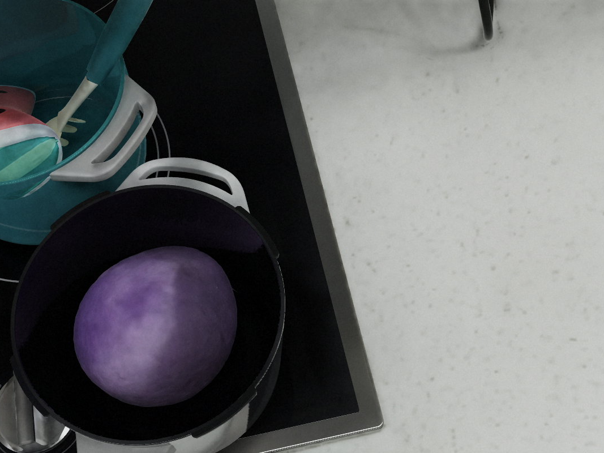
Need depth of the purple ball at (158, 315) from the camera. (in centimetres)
33.9 centimeters
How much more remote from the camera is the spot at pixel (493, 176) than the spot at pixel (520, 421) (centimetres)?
6.0 centimeters
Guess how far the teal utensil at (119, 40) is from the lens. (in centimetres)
36.7 centimeters
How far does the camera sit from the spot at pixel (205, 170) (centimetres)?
36.0 centimeters
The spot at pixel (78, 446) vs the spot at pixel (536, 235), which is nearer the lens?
the spot at pixel (78, 446)
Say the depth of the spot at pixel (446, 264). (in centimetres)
42.6 centimeters
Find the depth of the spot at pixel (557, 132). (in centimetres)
46.2 centimeters
